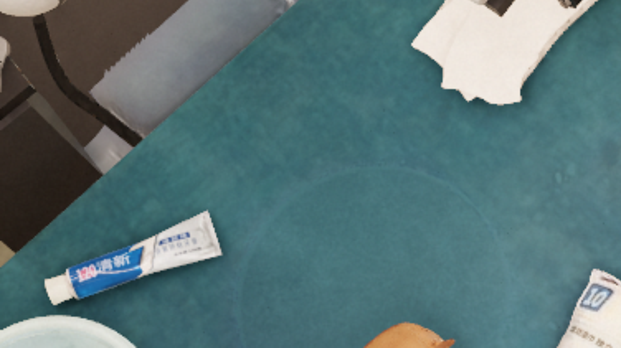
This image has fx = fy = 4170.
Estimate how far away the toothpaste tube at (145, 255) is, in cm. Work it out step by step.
Physical size ≈ 17.1 cm
Edge pixels: (66, 282), (214, 232)
Apparent size = √((214 − 66)² + (282 − 232)²) = 156 px
Depth = focal length × physical size / apparent size = 4170 × 17.1 / 156 = 457.1 cm
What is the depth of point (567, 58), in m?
4.598
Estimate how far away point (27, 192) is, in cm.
487.1
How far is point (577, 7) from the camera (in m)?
4.594
